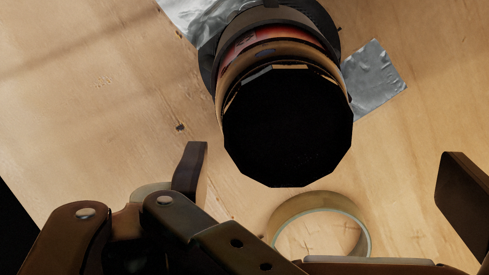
Does the spot at (359, 247) sit on the left-hand side of the gripper in this picture?
1: No
2: Yes
=> 1
With 8.7 in more along my pointing direction, would I still be short of the spot at (359, 247)?
1: No
2: Yes
=> 1
